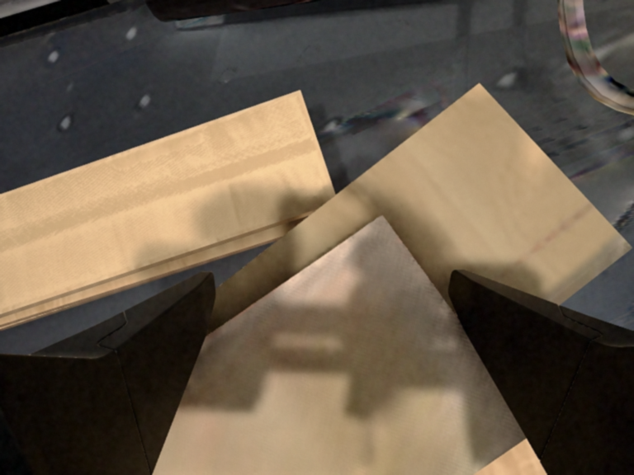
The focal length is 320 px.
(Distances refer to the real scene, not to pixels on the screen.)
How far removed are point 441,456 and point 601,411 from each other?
0.061 metres

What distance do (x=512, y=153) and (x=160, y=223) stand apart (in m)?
0.221

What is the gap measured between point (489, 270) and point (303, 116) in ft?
0.544

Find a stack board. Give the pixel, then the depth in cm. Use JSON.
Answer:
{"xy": [28, 313], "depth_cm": 24.9}

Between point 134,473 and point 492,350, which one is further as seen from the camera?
point 492,350

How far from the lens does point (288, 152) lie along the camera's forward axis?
23.0 cm

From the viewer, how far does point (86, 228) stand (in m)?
0.235

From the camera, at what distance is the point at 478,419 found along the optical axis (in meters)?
0.108

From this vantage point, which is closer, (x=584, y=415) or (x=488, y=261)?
(x=584, y=415)

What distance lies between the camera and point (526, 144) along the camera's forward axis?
0.129 meters

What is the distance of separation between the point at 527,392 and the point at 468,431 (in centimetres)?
3.6

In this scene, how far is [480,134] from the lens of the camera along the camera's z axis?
0.131 metres

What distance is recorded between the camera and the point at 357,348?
0.368ft

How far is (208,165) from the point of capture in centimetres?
23.3

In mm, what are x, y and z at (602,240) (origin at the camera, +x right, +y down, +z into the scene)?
(112, 1, 124)

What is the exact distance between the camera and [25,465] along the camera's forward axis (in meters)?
0.044

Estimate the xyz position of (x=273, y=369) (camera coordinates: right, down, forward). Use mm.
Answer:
(-15, 47, 114)

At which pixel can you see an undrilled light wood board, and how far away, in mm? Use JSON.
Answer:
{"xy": [230, 188], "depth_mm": 230}

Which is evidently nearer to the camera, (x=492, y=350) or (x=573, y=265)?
(x=492, y=350)
